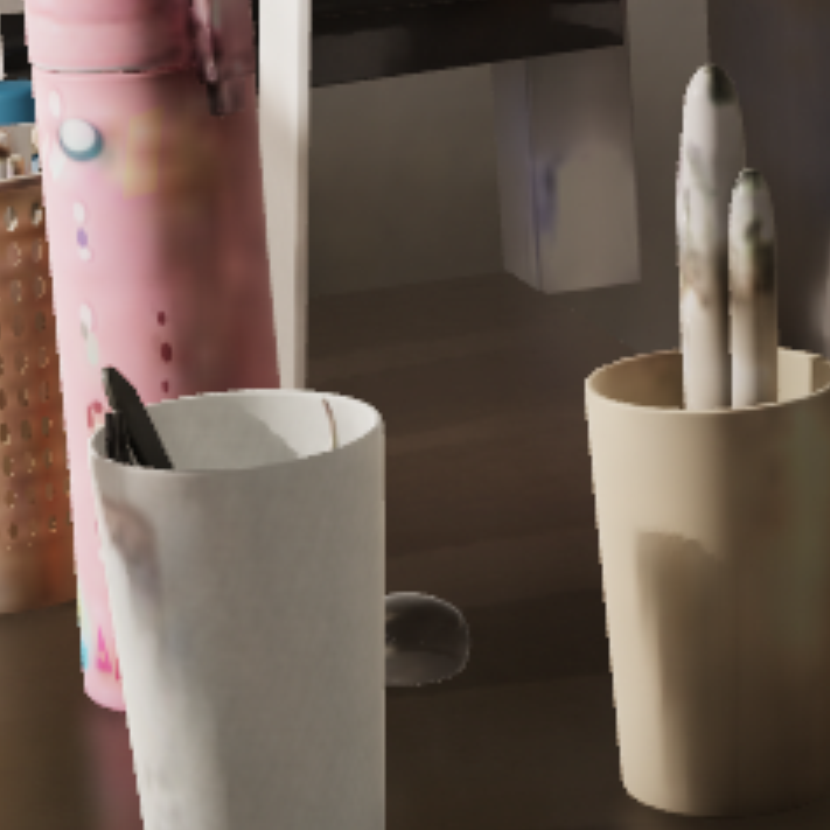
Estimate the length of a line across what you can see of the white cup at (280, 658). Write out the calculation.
Actual size ~ 6.5 cm
Opposite edges: (119, 658), (384, 658)
Apparent size = 384 - 119 = 265 px
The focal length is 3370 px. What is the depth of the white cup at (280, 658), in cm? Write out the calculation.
Depth = focal length * actual size / apparent size = 3370 * 6.5 / 265 = 82.7 cm
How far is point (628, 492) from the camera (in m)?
0.86
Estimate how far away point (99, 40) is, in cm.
94.0
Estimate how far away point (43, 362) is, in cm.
107.7
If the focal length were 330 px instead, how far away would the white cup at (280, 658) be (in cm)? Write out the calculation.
Depth = focal length * actual size / apparent size = 330 * 6.5 / 265 = 8.1 cm
